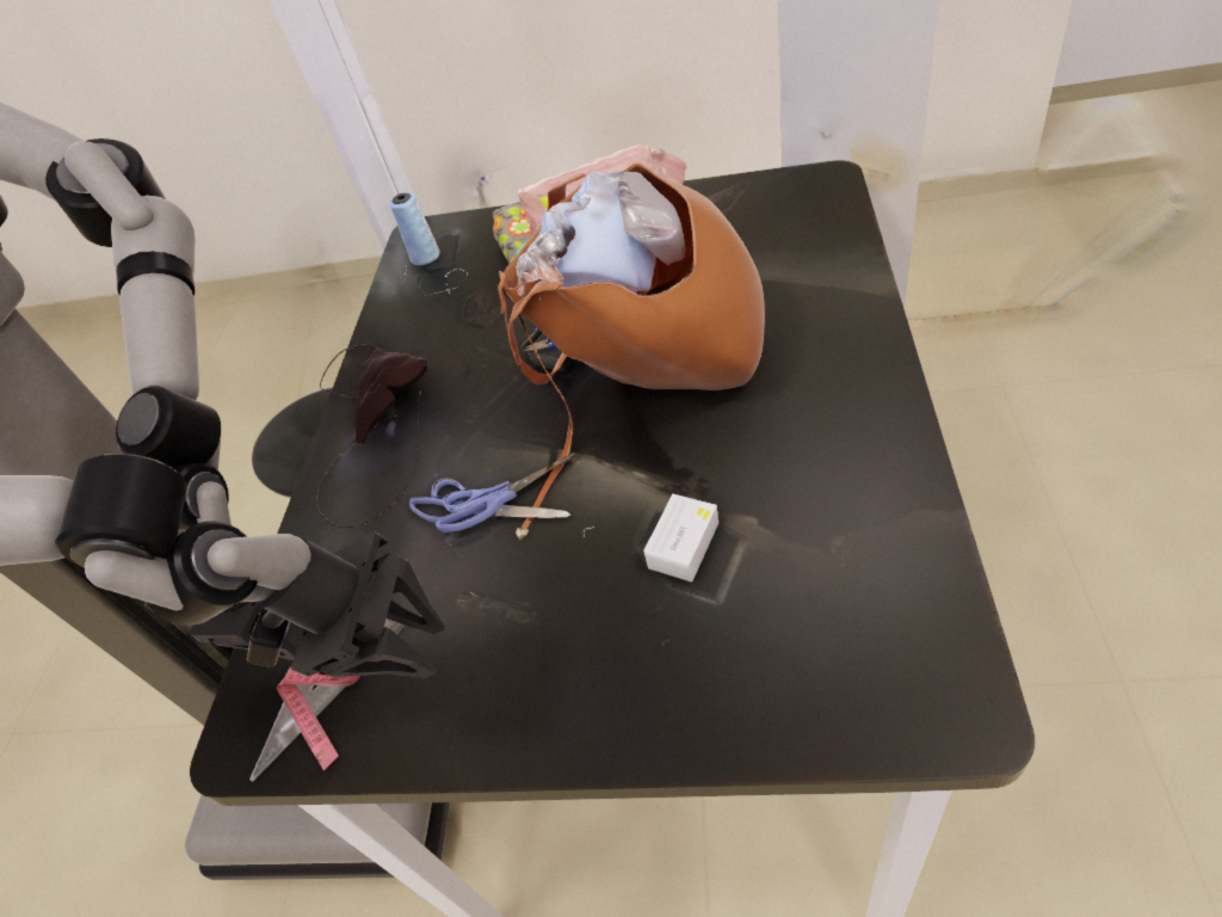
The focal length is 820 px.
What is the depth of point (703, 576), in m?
0.872
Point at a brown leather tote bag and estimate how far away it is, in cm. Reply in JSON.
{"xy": [679, 319], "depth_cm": 85.7}
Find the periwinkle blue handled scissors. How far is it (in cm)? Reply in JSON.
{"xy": [495, 493], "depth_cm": 97.5}
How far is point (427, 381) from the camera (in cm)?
116.2
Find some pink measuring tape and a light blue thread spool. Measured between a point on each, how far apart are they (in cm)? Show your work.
Pink measuring tape: pixel (306, 718), depth ≈ 84.1 cm
Light blue thread spool: pixel (409, 222), depth ≈ 129.5 cm
Difference in the image plane ≈ 63.9 cm
Depth difference = 129.5 − 84.1 = 45.4 cm
Distance = √(difference in the image plane² + depth difference²) = √(63.9² + 45.4²) = 78.4 cm
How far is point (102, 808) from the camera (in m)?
1.834
